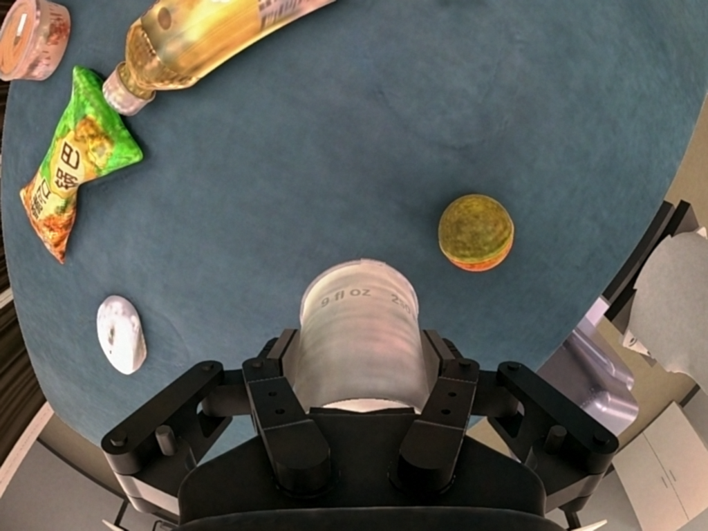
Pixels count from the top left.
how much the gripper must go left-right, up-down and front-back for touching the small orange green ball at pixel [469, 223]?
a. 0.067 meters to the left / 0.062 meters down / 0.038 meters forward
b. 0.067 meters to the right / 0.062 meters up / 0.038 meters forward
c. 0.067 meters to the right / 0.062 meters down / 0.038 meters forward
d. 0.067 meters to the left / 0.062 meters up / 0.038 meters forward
b.
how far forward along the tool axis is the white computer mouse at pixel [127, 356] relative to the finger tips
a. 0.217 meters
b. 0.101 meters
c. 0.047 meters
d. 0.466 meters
b.
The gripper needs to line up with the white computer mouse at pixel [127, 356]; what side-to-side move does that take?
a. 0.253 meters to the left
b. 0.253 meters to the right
a.
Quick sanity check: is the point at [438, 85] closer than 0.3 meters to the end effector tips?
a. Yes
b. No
a.
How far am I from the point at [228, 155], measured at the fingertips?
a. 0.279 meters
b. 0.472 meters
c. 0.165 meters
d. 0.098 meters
c.
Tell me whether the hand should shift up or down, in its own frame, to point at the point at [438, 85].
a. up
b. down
a.
